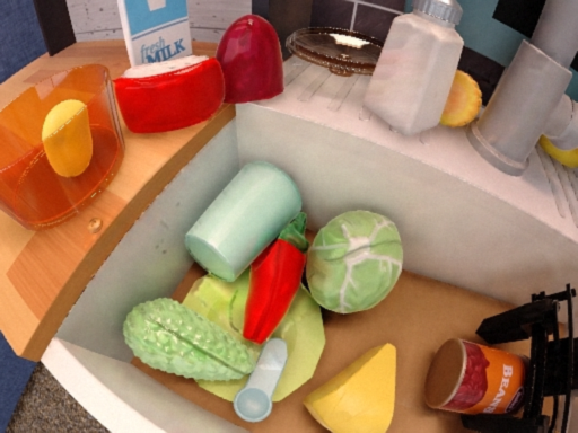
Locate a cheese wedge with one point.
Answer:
(349, 411)

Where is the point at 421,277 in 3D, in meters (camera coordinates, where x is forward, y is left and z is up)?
(0.191, -0.101, -0.047)

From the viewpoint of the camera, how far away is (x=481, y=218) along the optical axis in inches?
5.14

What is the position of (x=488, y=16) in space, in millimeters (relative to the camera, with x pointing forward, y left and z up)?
(105, -121, 122)

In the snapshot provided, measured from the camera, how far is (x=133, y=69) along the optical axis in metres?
0.109

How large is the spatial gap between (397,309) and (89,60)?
0.360 metres

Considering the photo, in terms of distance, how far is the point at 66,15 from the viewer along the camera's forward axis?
0.213 meters

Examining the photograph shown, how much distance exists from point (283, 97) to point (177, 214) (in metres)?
0.088

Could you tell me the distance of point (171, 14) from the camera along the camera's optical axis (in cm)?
11.8

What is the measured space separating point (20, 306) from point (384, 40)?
27.2 centimetres

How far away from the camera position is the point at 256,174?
0.166 metres

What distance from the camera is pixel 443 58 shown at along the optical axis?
10.1 cm

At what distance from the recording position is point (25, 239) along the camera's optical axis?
0.083 meters

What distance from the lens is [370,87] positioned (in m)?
0.138

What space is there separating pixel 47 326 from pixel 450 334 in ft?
0.749

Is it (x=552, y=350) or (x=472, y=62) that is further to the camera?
(x=472, y=62)

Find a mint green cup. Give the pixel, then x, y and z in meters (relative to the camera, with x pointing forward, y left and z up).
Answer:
(228, 226), at (0.143, 0.032, -0.005)

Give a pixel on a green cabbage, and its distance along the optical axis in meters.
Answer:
(368, 259), 0.136 meters

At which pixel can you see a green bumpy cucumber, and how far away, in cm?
(147, 332), 10.7 cm

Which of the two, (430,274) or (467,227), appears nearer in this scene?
(467,227)

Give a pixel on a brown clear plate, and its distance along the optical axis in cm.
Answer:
[306, 43], 16.9 cm

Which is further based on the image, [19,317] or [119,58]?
[119,58]

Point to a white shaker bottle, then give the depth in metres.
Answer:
(409, 76), 0.114 metres
